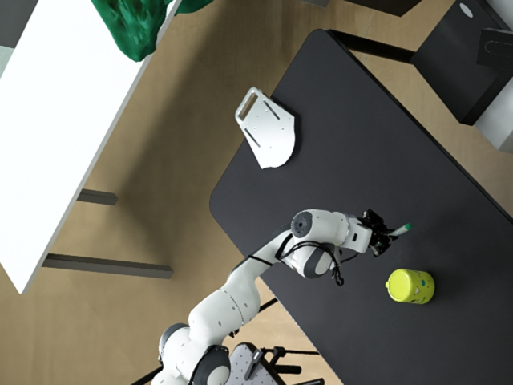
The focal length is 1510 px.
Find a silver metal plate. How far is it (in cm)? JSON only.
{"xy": [279, 144], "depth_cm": 445.9}
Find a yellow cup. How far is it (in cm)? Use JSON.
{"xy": [419, 284], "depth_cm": 395.7}
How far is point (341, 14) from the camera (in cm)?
539.1
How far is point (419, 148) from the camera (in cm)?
409.4
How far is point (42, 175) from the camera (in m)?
5.375
